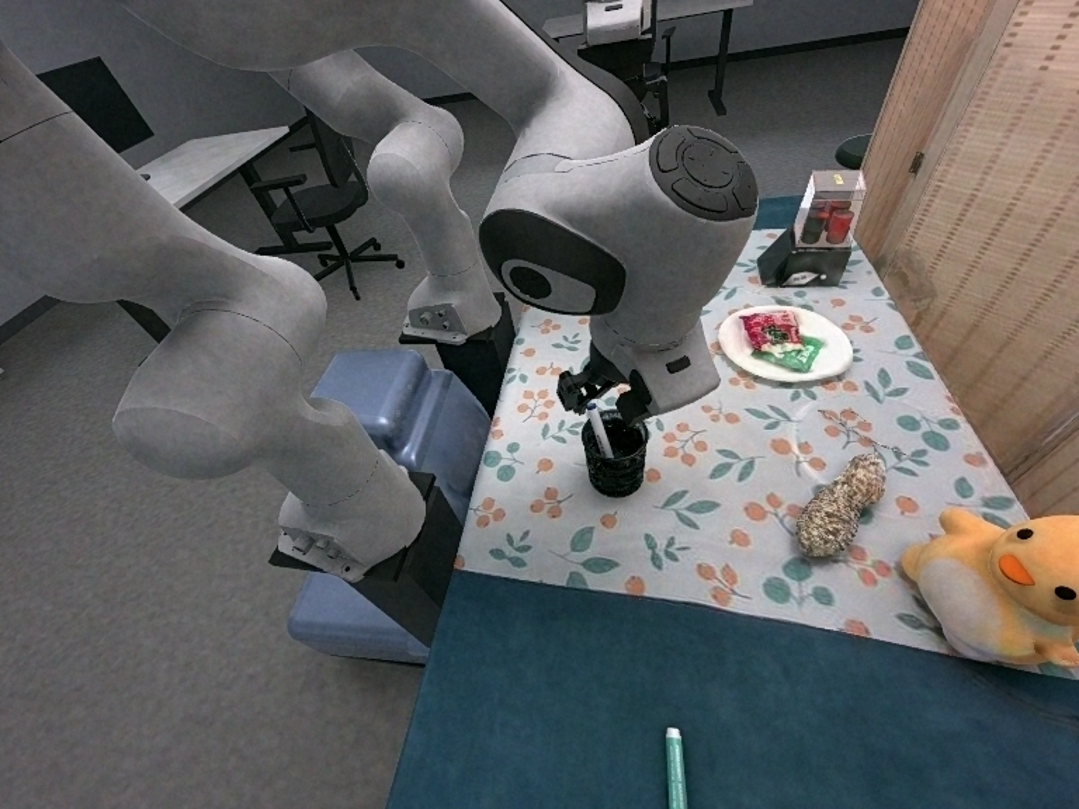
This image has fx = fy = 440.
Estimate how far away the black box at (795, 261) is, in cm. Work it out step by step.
Real size ~ 15.8 cm
Endpoints: (765, 251), (841, 278)
Apparent size = sqrt((841 - 765)**2 + (278 - 251)**2) = 81 px
Distance from the camera = focal length * real size / apparent size = 440 * 15.8 / 81 = 85.8 cm
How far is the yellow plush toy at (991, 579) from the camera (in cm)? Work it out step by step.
Real size ~ 13.4 cm
Endpoints: (987, 661), (995, 525)
Apparent size = sqrt((995 - 987)**2 + (661 - 525)**2) = 136 px
Distance from the camera = focal length * real size / apparent size = 440 * 13.4 / 136 = 43.4 cm
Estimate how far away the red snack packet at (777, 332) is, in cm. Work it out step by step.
Real size ~ 8.9 cm
Endpoints: (747, 335), (799, 330)
Apparent size = sqrt((799 - 747)**2 + (335 - 330)**2) = 52 px
Distance from the camera = focal length * real size / apparent size = 440 * 8.9 / 52 = 75.3 cm
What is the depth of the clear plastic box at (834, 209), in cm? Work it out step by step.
Real size ~ 10.5 cm
Endpoints: (802, 200), (859, 217)
Apparent size = sqrt((859 - 802)**2 + (217 - 200)**2) = 59 px
Distance from the camera = focal length * real size / apparent size = 440 * 10.5 / 59 = 78.3 cm
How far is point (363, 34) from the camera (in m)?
0.272
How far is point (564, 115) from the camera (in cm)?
30.7
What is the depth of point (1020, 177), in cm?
85.3
